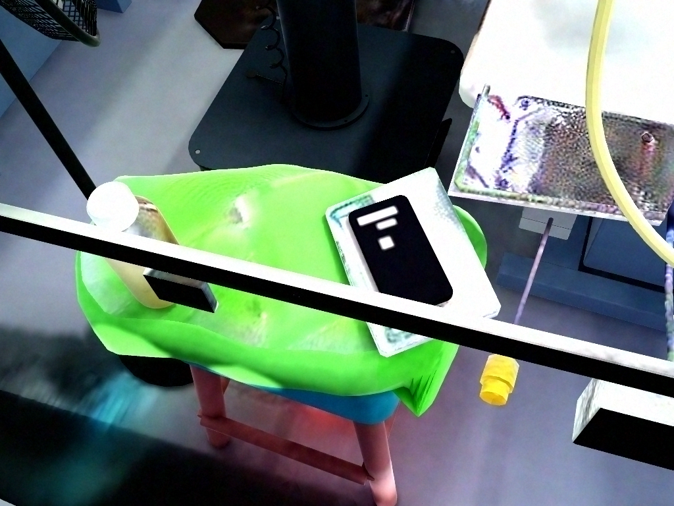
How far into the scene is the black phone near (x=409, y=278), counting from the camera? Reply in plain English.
It's 77.3 cm away.

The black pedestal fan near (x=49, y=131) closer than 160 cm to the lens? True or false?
true

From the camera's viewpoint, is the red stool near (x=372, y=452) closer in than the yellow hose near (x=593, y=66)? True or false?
false

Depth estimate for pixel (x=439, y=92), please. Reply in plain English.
153.9 cm, roughly.

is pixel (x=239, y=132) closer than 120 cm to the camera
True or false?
false

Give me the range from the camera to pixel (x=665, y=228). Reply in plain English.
Somewhere near 128.4 cm.

